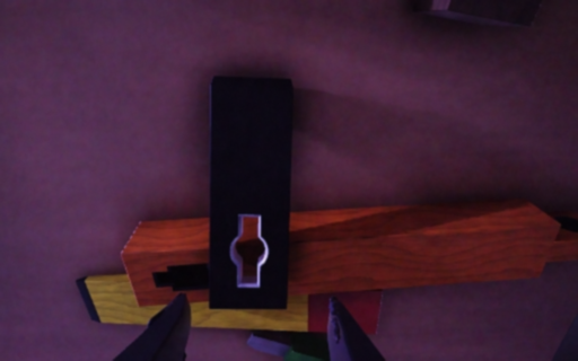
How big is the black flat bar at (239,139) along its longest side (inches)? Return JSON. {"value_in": 3}
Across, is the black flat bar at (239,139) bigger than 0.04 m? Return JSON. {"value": false}
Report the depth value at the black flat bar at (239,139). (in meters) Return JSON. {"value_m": 0.10}
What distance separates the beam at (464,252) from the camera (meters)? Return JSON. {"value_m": 0.12}
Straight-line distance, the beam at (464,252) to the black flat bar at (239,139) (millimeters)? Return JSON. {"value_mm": 93}
